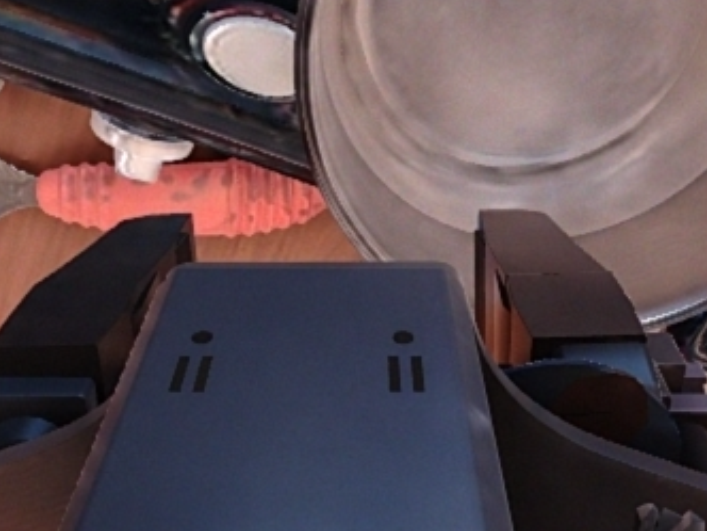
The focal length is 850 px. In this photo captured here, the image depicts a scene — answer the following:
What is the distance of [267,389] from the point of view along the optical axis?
64 millimetres

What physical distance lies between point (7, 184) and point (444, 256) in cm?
13.0

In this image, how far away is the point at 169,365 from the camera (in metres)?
0.067

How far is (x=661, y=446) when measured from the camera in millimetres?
101

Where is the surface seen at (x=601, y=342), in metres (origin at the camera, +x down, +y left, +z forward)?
(0.009, -0.031, 0.106)

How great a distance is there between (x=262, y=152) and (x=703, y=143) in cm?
10.5

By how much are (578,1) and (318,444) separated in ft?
0.510

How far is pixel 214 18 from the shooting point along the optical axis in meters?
0.181

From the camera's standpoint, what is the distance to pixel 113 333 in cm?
11.2

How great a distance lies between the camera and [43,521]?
95 millimetres

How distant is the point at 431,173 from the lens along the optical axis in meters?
0.198

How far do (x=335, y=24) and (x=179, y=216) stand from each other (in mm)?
58

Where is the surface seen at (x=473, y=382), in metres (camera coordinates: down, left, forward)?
(0.009, -0.009, 0.066)

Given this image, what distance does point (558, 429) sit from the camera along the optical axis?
0.089 metres

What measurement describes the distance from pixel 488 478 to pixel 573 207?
0.504 feet

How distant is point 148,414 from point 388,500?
19mm

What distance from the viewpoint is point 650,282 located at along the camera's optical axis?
0.181 m

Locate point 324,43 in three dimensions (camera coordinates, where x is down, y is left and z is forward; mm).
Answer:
(-45, 6, 169)
